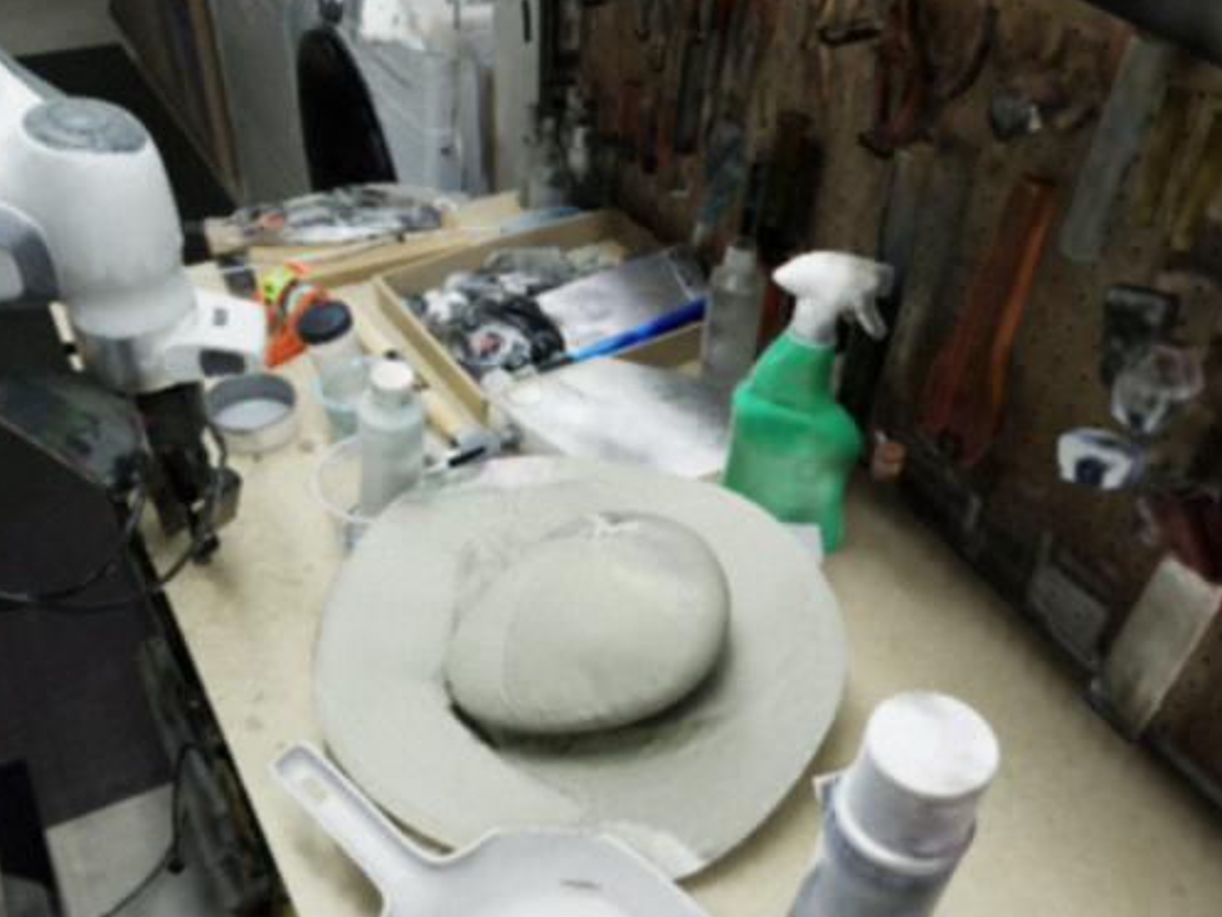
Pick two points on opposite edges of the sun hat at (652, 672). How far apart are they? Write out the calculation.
True size ≈ 38.5 cm
Endpoints: (317, 626), (839, 698)
Size in pixels = √((839 - 317)² + (698 - 626)²) = 527 px
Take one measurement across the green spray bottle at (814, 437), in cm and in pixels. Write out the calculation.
True size ≈ 10.6 cm
Endpoints: (732, 418), (861, 448)
Size in pixels = √((861 - 732)² + (448 - 418)²) = 132 px
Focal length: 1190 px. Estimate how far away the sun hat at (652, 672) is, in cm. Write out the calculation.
Distance = focal length × true size / size in pixels = 1190 × 38.5 / 527 = 86.9 cm
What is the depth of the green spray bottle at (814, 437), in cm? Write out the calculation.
Distance = focal length × true size / size in pixels = 1190 × 10.6 / 132 = 95.6 cm
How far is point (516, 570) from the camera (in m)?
0.84
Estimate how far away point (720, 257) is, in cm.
121.3
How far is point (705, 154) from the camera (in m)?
1.13
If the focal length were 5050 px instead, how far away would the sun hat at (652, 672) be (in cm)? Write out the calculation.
Distance = focal length × true size / size in pixels = 5050 × 38.5 / 527 = 368.9 cm
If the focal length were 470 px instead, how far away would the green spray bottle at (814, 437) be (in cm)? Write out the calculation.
Distance = focal length × true size / size in pixels = 470 × 10.6 / 132 = 37.7 cm
